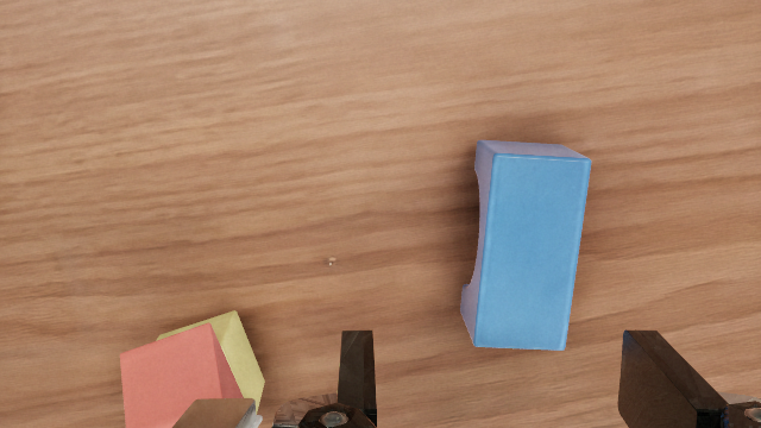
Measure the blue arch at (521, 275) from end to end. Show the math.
True size ≈ 6.3 cm
Endpoints: (514, 348), (535, 142)
Apparent size = √((535 - 514)² + (348 - 142)²) = 207 px
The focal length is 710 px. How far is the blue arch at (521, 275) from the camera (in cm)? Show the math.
Depth = focal length · true size / apparent size = 710 · 6.3 / 207 = 21.6 cm
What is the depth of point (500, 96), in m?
0.23
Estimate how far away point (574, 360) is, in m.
0.25
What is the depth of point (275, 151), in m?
0.23
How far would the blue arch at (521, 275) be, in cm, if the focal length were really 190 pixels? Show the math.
Depth = focal length · true size / apparent size = 190 · 6.3 / 207 = 5.8 cm
